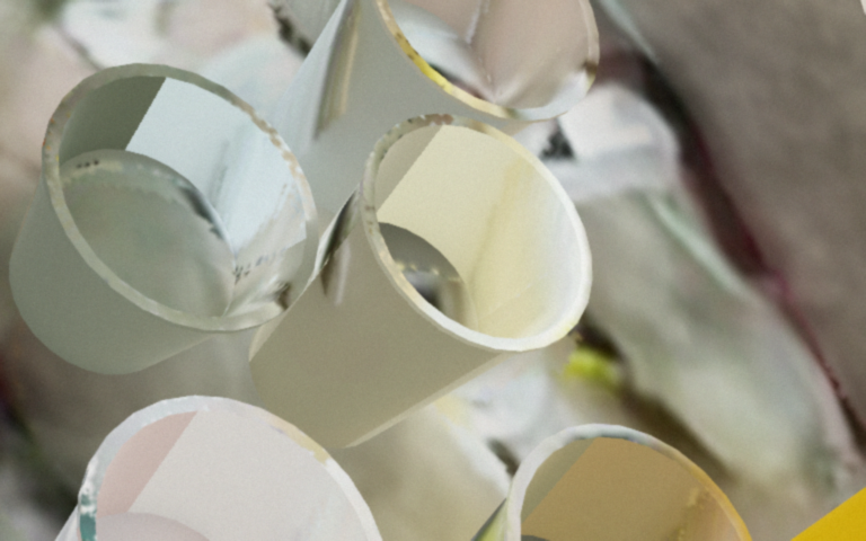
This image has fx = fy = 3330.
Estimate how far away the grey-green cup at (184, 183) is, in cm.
99.6
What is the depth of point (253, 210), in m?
1.004
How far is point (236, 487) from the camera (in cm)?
91.4
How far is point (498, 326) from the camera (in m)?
1.011
